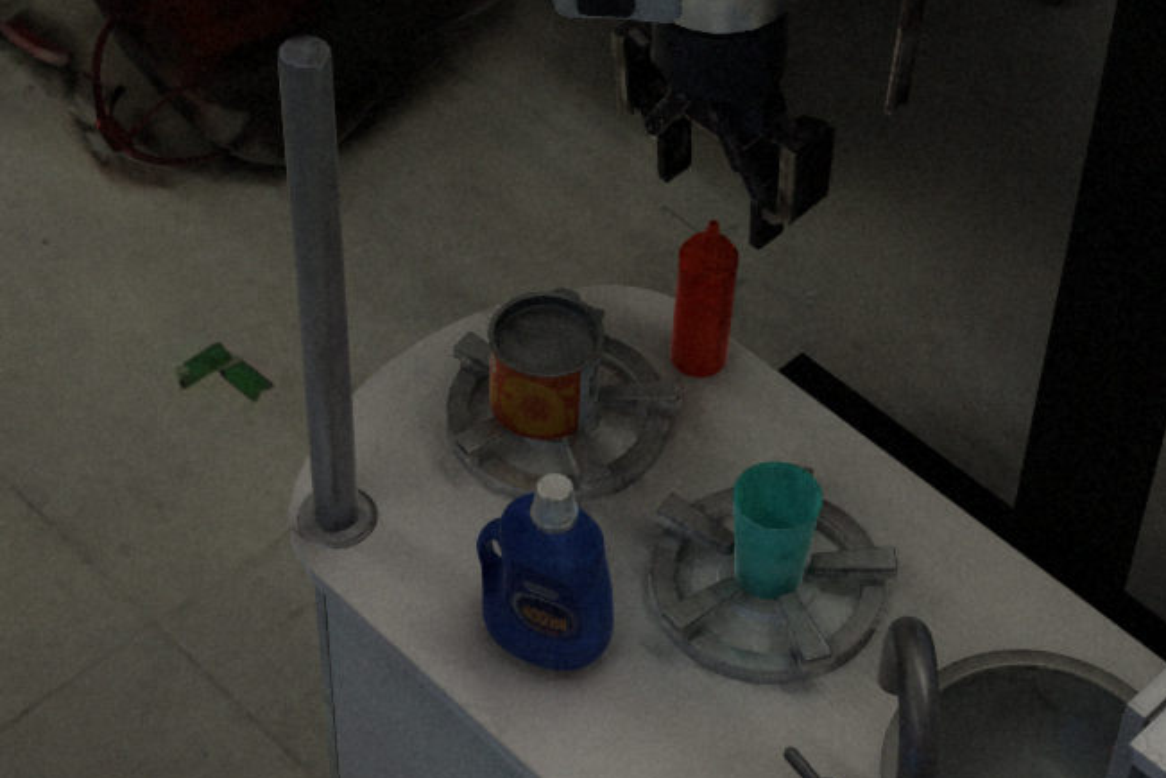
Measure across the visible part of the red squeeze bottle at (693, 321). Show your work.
Actual size ≈ 3.4 cm
Opposite edges: (673, 319), (730, 325)
Size in pixels = √((730 − 673)² + (325 − 319)²) = 57 px
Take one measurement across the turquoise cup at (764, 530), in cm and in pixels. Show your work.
Actual size ≈ 4.4 cm
Opposite edges: (734, 530), (814, 530)
Size in pixels = 814 − 734 = 80 px
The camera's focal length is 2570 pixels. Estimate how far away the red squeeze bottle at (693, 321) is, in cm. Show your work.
Depth = focal length × actual size ÷ size in pixels = 2570 × 3.4 ÷ 57 = 153.3 cm
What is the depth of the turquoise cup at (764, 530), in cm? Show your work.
Depth = focal length × actual size ÷ size in pixels = 2570 × 4.4 ÷ 80 = 141.4 cm
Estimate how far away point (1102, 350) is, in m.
1.68
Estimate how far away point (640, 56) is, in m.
1.43
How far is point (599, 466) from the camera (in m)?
1.46
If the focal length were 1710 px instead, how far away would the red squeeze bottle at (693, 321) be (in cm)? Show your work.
Depth = focal length × actual size ÷ size in pixels = 1710 × 3.4 ÷ 57 = 102.0 cm
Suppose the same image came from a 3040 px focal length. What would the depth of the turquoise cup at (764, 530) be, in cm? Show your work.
Depth = focal length × actual size ÷ size in pixels = 3040 × 4.4 ÷ 80 = 167.2 cm
